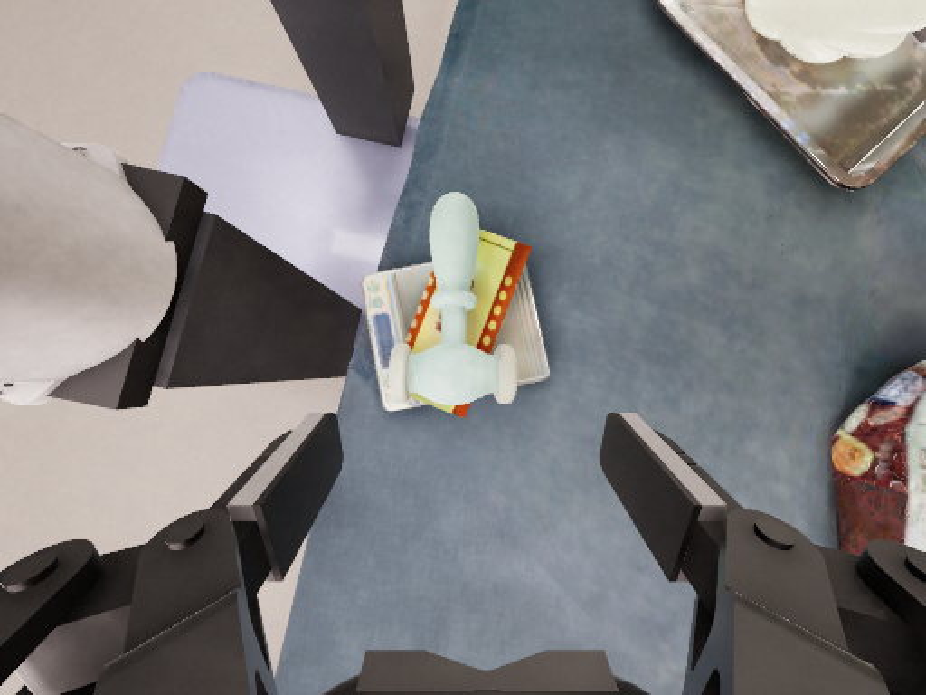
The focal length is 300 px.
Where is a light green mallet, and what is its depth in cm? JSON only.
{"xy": [449, 371], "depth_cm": 15.8}
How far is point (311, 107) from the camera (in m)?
0.65
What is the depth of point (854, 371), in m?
0.24
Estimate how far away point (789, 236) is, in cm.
25.0
